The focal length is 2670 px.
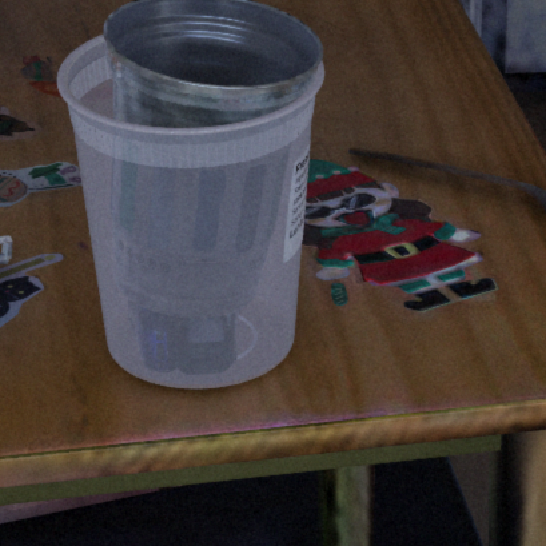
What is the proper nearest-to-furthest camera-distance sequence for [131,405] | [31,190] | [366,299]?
1. [131,405]
2. [366,299]
3. [31,190]

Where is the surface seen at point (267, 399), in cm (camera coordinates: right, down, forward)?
(-0.2, 5.7, 118.9)

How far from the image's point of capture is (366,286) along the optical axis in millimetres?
1276

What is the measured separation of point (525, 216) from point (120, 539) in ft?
2.510

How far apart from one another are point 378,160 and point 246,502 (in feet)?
2.352

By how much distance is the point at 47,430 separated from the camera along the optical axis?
117.0 centimetres

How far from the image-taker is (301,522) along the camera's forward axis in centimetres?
203.8

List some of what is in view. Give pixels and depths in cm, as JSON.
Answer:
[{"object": "translucent tub", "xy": [206, 247], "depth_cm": 115.2}]

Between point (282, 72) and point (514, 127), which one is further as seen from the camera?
point (514, 127)

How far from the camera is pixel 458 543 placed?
2010 mm

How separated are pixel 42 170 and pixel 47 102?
82 mm

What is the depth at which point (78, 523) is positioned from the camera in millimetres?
2041

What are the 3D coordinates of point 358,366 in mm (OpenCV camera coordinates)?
(39, 42, 1212)

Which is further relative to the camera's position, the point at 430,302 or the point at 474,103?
the point at 474,103

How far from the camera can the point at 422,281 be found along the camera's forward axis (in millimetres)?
1279

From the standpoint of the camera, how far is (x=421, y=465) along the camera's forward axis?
6.902ft

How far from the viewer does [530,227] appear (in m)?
1.324

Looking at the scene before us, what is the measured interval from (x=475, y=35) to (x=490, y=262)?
264mm
